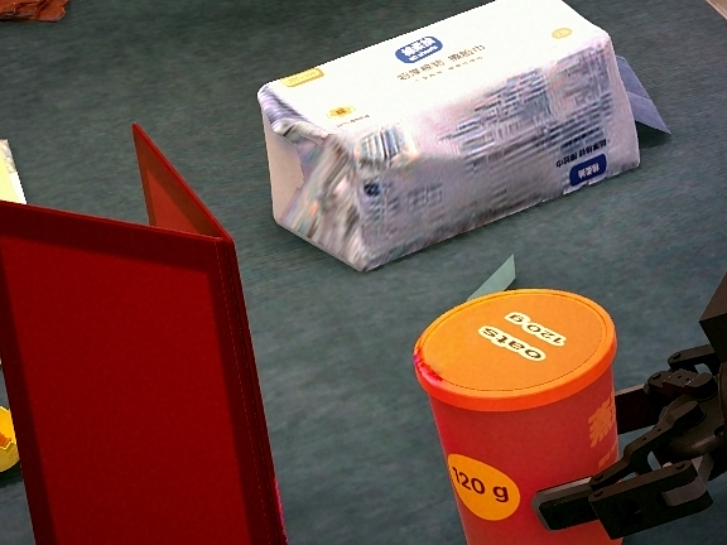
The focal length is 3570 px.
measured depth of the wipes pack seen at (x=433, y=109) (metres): 2.20
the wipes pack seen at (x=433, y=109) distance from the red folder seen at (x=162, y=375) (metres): 0.44
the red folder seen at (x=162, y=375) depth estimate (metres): 1.81
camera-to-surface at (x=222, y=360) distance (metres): 1.78
